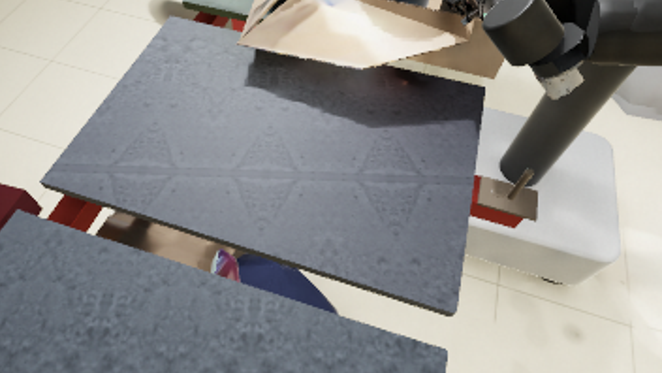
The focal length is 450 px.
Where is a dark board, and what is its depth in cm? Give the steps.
Position in the image: (243, 121)
Opposite edges: (112, 89), (470, 203)
Size in pixels = sqrt((470 - 112)**2 + (203 - 89)**2) = 376 px
Real size ~ 59.5 cm
Depth = focal length * real size / size in pixels = 450 * 59.5 / 376 = 71.2 cm
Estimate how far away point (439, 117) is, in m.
0.73
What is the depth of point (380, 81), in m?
0.78
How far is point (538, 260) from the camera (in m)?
1.35
